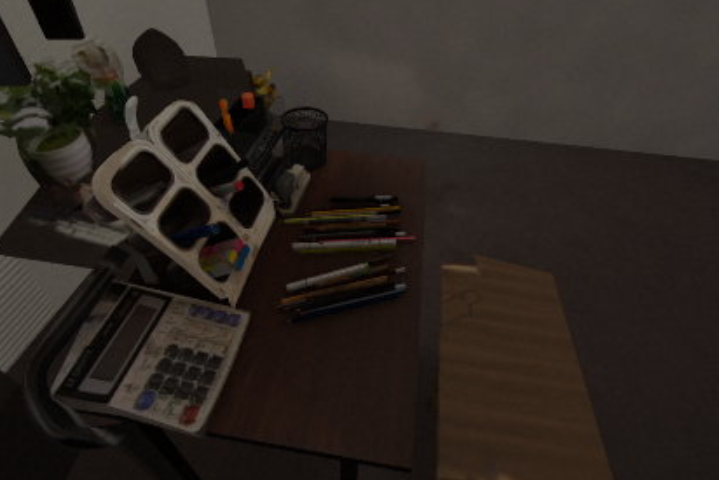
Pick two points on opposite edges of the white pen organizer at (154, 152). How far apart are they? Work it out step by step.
Real span ≈ 25.0 cm
Edge pixels: (103, 162), (265, 235)
Span in the image = sqrt((265 - 103)^2 + (235 - 162)^2) = 178 px
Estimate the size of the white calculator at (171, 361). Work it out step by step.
Real span ≈ 18.3 cm
Edge pixels: (75, 339), (228, 375)
Span in the image = sqrt((228 - 75)^2 + (375 - 339)^2) = 157 px
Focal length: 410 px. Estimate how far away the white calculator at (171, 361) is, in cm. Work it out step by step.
Distance = focal length * real span / span in the image = 410 * 18.3 / 157 = 47.8 cm
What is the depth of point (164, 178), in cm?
52.1
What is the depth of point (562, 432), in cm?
70.9
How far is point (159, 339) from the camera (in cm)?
50.0
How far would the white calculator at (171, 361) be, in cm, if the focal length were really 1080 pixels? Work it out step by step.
Distance = focal length * real span / span in the image = 1080 * 18.3 / 157 = 125.9 cm
